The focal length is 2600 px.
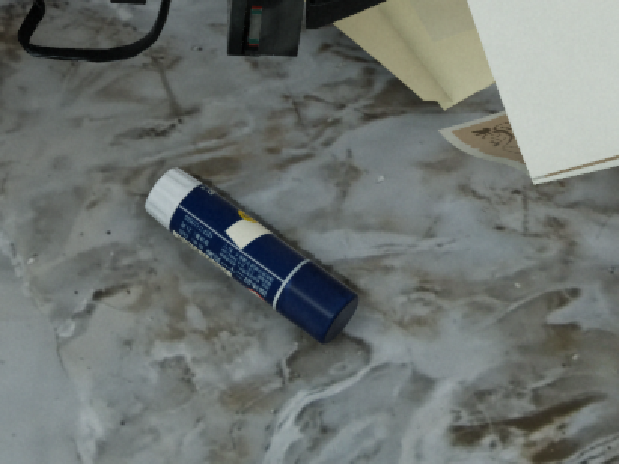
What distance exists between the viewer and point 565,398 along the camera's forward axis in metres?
1.081

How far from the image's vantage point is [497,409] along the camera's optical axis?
1.078 meters

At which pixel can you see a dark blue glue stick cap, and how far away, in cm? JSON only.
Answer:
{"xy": [321, 294], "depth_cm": 107.0}

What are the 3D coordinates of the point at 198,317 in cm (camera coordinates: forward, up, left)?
(109.2, -3.6, 4.7)

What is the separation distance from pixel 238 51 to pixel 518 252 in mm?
177

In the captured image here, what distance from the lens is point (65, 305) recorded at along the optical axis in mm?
1092

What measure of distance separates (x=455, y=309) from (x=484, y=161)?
7.3 centimetres

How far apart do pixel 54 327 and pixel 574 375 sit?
218 mm

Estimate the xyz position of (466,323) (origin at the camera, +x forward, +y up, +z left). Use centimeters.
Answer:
(109.5, -3.8, -6.6)

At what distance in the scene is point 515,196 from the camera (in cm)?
112.4

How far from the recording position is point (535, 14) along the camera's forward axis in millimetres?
970

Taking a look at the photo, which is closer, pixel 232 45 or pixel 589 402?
pixel 232 45

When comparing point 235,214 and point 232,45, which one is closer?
point 232,45

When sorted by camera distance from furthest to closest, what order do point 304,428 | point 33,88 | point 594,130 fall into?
1. point 33,88
2. point 304,428
3. point 594,130

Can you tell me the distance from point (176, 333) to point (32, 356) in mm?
61

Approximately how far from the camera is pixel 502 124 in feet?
3.451

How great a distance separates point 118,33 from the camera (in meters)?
1.155

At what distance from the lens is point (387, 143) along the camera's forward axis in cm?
113.4
